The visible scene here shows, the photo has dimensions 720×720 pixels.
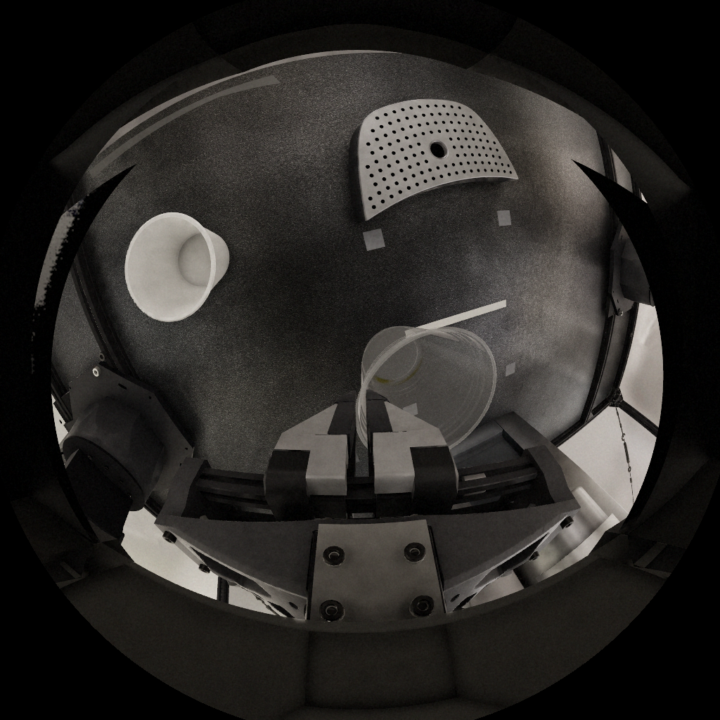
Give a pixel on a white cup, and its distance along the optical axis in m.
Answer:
[170, 244], 0.166 m

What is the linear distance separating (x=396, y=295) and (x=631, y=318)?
27.01 inches

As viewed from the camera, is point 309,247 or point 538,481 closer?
point 538,481

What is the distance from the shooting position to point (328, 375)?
28.7cm

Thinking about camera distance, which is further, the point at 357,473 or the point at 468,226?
the point at 357,473

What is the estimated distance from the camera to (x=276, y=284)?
0.23 meters

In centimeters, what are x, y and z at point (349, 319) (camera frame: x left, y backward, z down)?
(1.0, -26.5, -4.2)

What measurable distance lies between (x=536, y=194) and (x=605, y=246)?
237 mm

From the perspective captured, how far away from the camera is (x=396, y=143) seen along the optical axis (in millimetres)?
168

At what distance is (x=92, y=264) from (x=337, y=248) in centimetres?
28.2

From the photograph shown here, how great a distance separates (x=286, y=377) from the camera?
277mm

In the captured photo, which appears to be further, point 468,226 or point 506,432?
point 506,432

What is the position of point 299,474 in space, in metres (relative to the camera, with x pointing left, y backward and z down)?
(0.019, -0.073, 0.035)

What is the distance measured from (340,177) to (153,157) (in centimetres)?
19.6

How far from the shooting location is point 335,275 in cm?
24.2

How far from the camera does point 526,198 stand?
241 millimetres

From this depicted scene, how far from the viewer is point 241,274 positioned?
0.723 ft

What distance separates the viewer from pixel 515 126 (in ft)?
0.64
